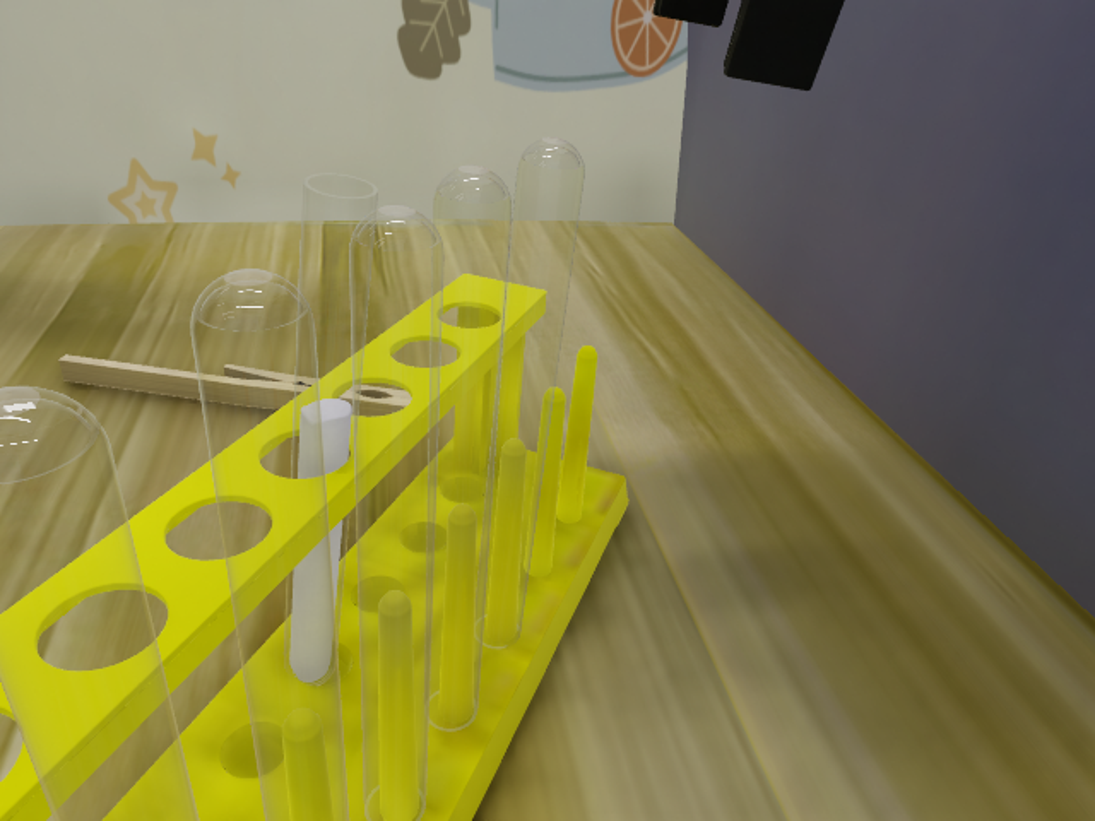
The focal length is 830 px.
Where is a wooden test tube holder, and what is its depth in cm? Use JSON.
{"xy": [86, 368], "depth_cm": 39.1}
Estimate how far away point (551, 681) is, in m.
0.262
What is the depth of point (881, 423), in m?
0.423
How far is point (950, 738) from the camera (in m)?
0.255
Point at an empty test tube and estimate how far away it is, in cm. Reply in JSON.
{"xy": [408, 330], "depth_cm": 13.3}
